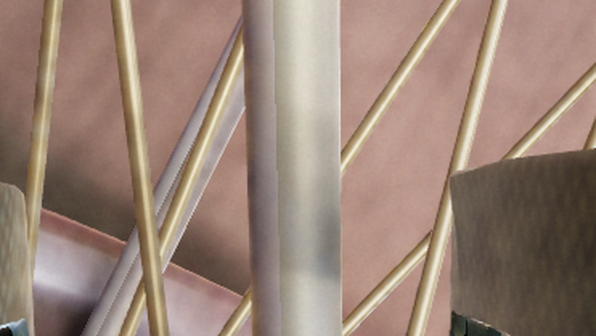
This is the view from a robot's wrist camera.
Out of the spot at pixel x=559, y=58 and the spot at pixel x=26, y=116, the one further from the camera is the spot at pixel x=559, y=58.
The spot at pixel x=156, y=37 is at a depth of 23.0 cm.
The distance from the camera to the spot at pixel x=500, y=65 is 29.5 cm.
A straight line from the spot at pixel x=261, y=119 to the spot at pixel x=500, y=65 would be 22.1 cm long.
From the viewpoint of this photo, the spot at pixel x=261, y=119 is 8.1 cm away.
